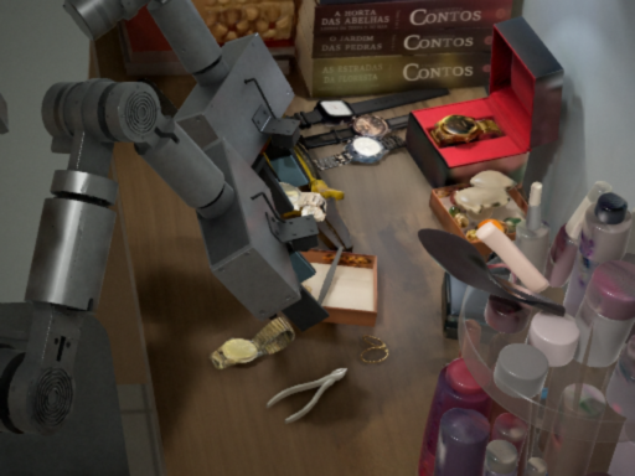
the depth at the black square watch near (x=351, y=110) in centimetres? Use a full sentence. The range from the camera to the black square watch near (x=351, y=110) is 241 cm.
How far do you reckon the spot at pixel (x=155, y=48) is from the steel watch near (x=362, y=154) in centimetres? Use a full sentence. The estimated distance from the steel watch near (x=362, y=154) to the spot at pixel (x=155, y=48) is 28 cm.
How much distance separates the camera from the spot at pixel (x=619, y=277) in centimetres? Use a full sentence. The camera sees the spot at pixel (x=619, y=277) at a depth of 178 cm.
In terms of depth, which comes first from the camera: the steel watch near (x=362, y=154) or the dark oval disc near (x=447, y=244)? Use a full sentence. In this photo, of the steel watch near (x=362, y=154) and the dark oval disc near (x=447, y=244), the one closer to the camera is the dark oval disc.
